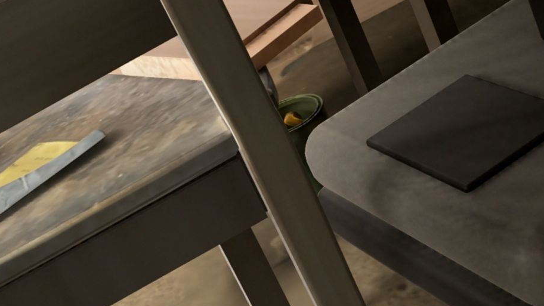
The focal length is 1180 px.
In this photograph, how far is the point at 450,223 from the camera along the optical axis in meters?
1.160

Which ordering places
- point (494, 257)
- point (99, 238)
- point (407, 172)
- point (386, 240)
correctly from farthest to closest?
point (386, 240), point (407, 172), point (494, 257), point (99, 238)

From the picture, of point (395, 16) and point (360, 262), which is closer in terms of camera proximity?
point (360, 262)

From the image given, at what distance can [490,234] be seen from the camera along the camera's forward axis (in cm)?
110.5

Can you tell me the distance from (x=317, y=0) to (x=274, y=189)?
4.399ft

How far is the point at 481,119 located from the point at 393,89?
0.185 meters

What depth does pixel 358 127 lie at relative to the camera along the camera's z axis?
1377 millimetres

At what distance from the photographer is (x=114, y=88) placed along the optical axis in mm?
1014

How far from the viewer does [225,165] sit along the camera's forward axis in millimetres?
854

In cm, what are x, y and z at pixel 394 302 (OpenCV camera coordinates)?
(14.5, 17.6, 140.1)

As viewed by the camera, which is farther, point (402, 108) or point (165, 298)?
point (165, 298)

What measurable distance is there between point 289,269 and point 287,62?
27.39 inches

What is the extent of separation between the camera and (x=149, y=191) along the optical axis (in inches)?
32.87

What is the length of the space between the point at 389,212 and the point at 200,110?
0.429 m

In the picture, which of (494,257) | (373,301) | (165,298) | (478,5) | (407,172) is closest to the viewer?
(494,257)

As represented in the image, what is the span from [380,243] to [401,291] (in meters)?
0.101

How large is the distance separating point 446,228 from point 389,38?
951 millimetres

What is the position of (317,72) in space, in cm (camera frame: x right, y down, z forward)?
(7.9, -14.1, 207.9)

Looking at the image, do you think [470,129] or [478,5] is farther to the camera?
[478,5]

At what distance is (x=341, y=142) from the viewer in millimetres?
1368

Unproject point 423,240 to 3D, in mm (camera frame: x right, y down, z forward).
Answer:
(157, 90, 1230)

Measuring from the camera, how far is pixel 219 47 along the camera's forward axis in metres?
0.793

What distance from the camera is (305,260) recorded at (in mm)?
878
